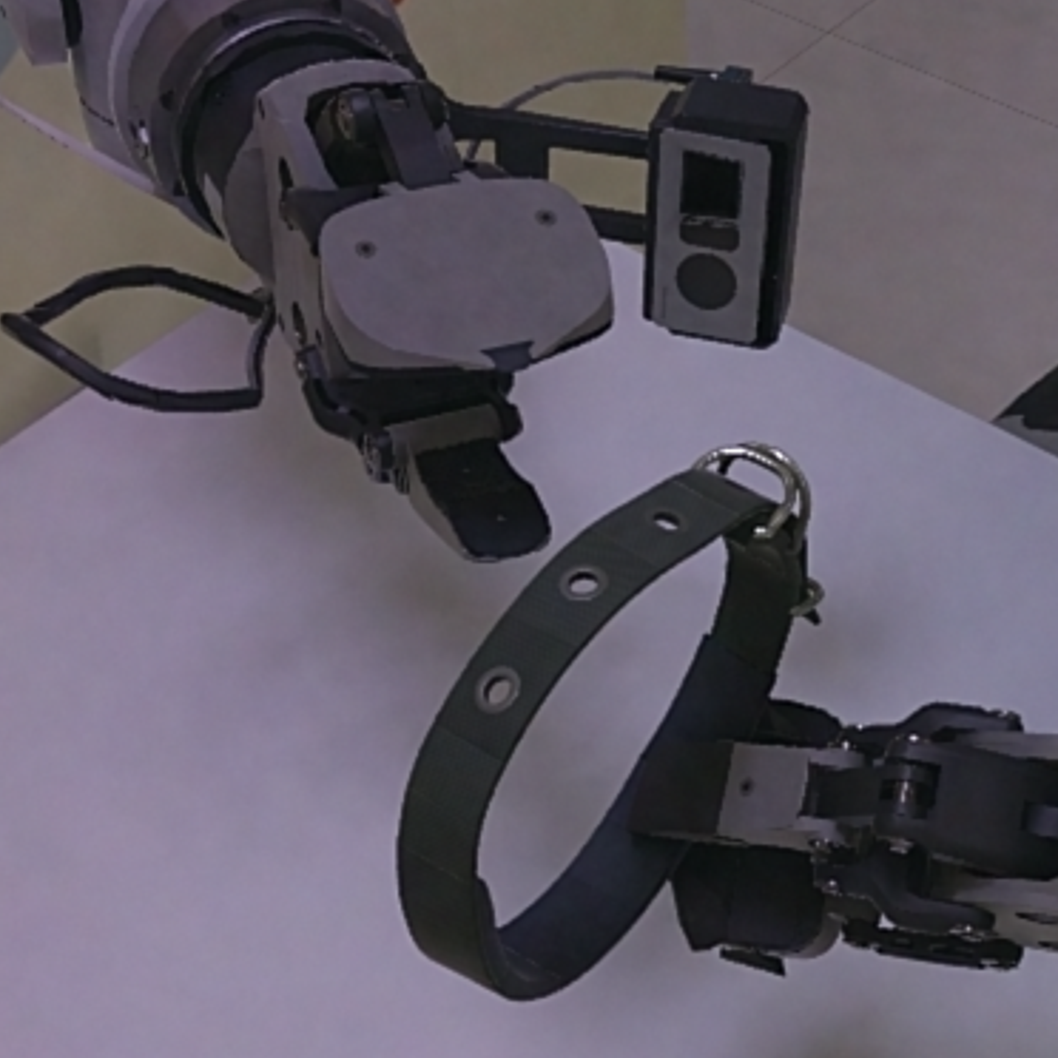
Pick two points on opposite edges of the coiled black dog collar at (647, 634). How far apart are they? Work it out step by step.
True size ≈ 12.8 cm
Opposite edges: (452, 970), (758, 444)
Apparent size = √((758 - 452)² + (970 - 444)²) = 609 px
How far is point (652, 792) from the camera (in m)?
0.478
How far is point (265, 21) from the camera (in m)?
0.519
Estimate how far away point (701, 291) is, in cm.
55.2
